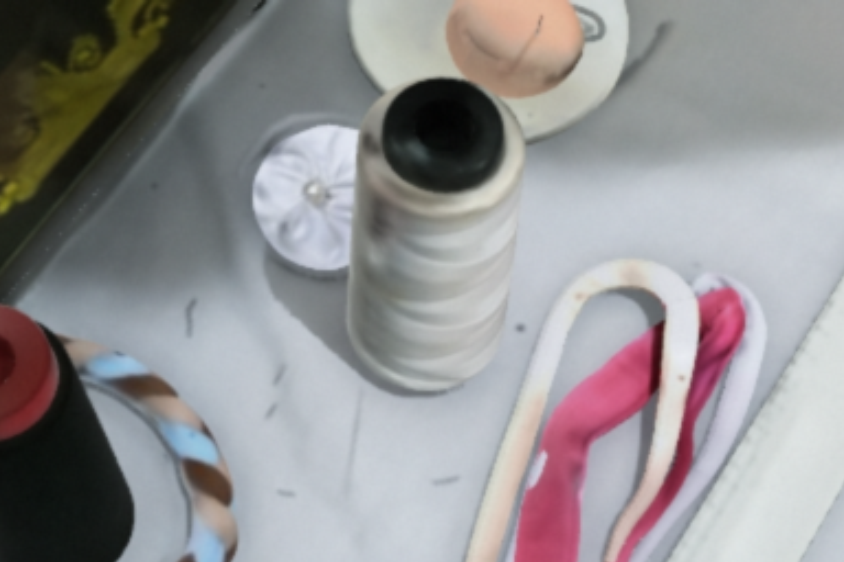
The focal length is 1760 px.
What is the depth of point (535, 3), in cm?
56.4
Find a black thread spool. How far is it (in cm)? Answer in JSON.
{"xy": [29, 422], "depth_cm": 41.1}
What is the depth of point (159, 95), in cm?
49.5
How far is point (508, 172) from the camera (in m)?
0.444
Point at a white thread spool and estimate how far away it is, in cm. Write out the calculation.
Position in the image: (440, 137)
Edge pixels: (351, 227), (516, 239)
Apparent span = sqrt((516 - 351)**2 + (239 - 227)**2) = 165 px
True span ~ 4.4 cm
Distance from the camera = focal length * true span / apparent span = 1760 * 4.4 / 165 = 46.9 cm
